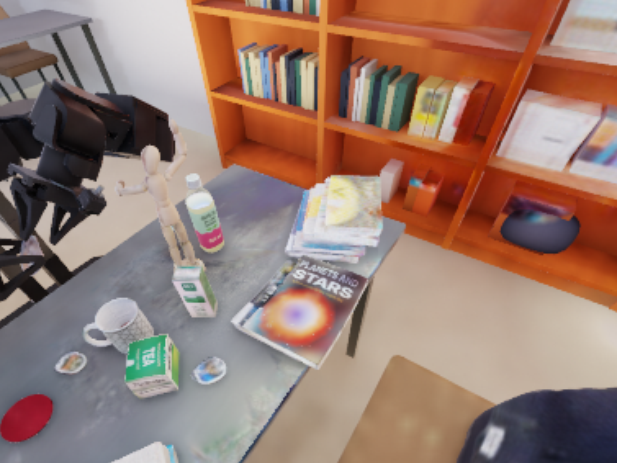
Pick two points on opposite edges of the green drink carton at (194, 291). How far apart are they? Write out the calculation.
Real size ~ 6.4 cm
Endpoints: (182, 297), (210, 284)
Size in the image = sqrt((210 - 182)**2 + (297 - 284)**2) = 31 px
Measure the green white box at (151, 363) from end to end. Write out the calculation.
Real size ~ 10.4 cm
Endpoints: (145, 338), (158, 393)
Size in the image = sqrt((158 - 145)**2 + (393 - 338)**2) = 57 px
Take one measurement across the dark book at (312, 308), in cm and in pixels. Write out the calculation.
Real size ~ 17.1 cm
Endpoints: (276, 288), (345, 326)
Size in the image = sqrt((345 - 276)**2 + (326 - 288)**2) = 79 px
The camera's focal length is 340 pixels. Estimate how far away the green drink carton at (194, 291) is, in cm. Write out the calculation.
Depth = focal length * real size / size in the image = 340 * 6.4 / 31 = 70.2 cm
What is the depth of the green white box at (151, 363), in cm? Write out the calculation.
Depth = focal length * real size / size in the image = 340 * 10.4 / 57 = 62.0 cm
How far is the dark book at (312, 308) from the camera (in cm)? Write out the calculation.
Depth = focal length * real size / size in the image = 340 * 17.1 / 79 = 73.6 cm
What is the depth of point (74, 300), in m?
0.786
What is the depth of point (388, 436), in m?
0.860
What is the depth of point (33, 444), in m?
0.584
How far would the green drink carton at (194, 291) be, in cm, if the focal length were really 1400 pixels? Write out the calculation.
Depth = focal length * real size / size in the image = 1400 * 6.4 / 31 = 289.0 cm
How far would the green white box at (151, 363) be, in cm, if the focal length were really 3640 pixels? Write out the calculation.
Depth = focal length * real size / size in the image = 3640 * 10.4 / 57 = 664.1 cm
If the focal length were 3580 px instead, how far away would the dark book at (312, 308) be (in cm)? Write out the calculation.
Depth = focal length * real size / size in the image = 3580 * 17.1 / 79 = 774.9 cm
